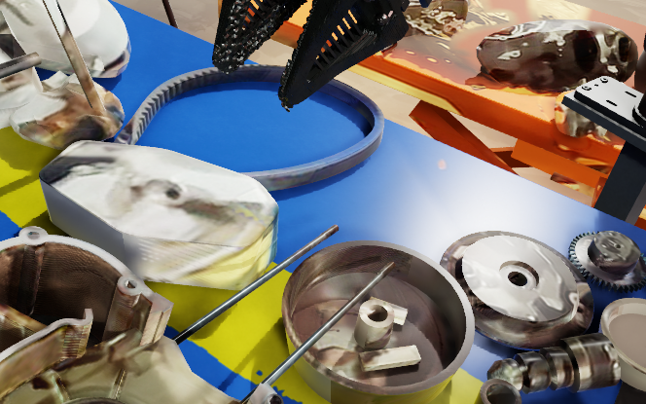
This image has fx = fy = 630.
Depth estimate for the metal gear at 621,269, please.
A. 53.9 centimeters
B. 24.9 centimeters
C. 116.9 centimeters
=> A.
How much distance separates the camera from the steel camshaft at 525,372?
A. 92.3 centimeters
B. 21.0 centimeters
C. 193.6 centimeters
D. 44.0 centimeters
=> D.
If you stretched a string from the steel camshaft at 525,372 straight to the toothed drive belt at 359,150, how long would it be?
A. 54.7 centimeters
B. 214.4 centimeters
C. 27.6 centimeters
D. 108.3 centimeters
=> C.
